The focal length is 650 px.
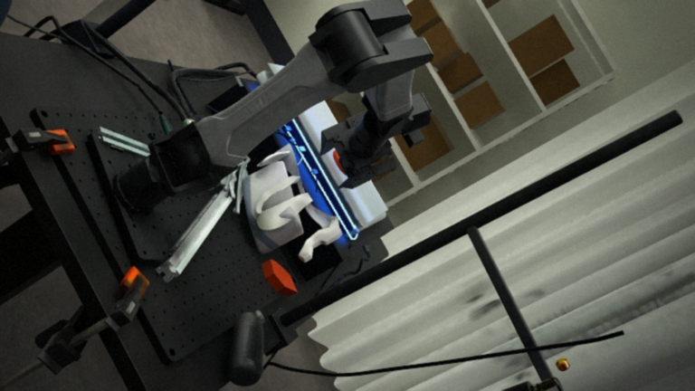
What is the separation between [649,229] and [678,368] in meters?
0.51

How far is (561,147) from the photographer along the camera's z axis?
2.55m

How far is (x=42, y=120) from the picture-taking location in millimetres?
848

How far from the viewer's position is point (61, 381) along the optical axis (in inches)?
63.54

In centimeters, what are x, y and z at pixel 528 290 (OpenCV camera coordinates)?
(67.8, 35.5, 244.7)

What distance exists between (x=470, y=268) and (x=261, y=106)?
6.305ft

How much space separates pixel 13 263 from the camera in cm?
93.1

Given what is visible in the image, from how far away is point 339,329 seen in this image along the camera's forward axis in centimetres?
273.5

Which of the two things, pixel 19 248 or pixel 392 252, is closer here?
pixel 19 248

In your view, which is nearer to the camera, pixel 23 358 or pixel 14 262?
pixel 14 262

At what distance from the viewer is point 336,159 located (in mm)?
1421

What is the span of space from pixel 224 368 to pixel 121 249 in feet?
0.76

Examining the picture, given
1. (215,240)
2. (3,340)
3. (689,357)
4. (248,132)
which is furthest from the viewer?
(689,357)

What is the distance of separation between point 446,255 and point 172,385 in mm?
1945

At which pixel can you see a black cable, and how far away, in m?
(144, 78), 1.077 m

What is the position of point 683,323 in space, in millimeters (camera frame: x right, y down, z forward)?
(1111, 423, 2152)

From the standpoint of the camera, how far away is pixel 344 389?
2.73 meters

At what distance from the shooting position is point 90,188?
86.3 cm
